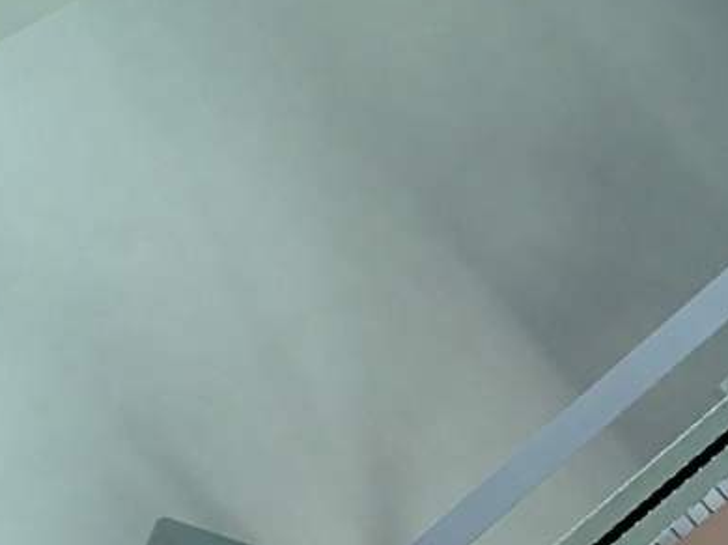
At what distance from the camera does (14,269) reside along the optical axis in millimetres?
5609

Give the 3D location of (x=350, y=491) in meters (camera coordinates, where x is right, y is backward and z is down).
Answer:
(-0.015, -5.794, 0.233)

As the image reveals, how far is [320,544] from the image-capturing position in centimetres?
568.4

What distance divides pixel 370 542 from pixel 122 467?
0.361m

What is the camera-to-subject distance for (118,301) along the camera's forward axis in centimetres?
571.3

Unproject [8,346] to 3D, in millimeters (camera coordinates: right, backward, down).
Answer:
(-359, -5509, 75)

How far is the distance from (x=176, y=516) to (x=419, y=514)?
16.58 inches

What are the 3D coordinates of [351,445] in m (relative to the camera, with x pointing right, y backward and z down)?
(-0.013, -5.858, 0.186)

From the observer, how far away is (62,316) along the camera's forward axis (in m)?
5.617

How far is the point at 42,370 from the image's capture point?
5.524 meters

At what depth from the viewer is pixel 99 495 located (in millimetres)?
5451

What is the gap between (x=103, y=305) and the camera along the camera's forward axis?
223.91 inches

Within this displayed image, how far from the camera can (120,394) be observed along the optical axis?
5.598 meters

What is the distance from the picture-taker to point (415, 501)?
587.6 centimetres
